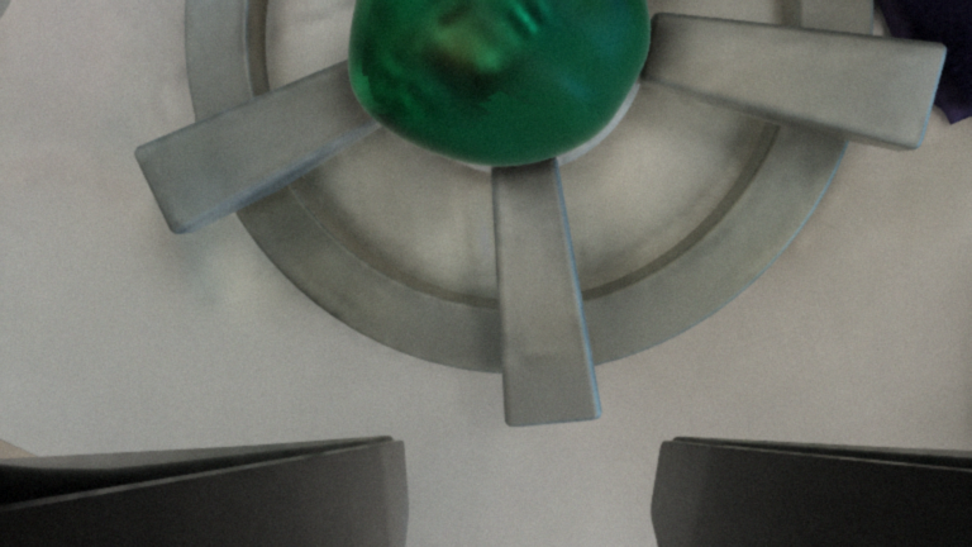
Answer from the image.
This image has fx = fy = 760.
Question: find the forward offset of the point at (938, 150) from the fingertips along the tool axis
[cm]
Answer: 7.4 cm more.

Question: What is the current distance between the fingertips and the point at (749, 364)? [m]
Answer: 0.082 m away.

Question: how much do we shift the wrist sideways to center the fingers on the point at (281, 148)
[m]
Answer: I'd say 0.041 m left.

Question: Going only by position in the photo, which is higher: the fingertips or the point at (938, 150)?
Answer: In the photo, the point at (938, 150) appears higher than the fingertips.

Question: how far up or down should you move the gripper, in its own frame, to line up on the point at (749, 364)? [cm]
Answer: You'd move 3.1 cm down.

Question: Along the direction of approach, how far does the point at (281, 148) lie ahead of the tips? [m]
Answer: About 0.063 m along the axis.

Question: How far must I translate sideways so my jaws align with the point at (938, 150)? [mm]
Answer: Approximately 81 mm right.

